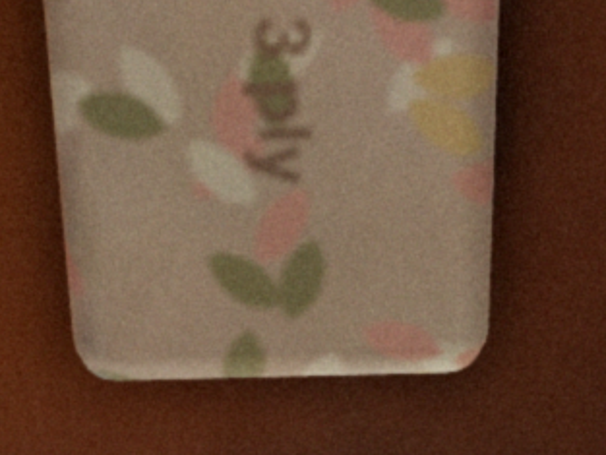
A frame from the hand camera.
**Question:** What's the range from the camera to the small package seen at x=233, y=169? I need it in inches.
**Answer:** Roughly 5.3 in from the viewpoint.

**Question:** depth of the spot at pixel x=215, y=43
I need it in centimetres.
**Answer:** That's 12.9 cm.

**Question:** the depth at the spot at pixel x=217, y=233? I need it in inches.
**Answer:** I'd say 5.4 in.

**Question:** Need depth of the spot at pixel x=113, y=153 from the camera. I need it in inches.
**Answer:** It's about 5.2 in away.

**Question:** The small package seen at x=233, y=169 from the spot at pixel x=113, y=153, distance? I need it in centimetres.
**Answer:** Best guess: 1.6 cm.

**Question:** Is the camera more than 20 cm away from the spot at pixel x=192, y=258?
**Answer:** nope

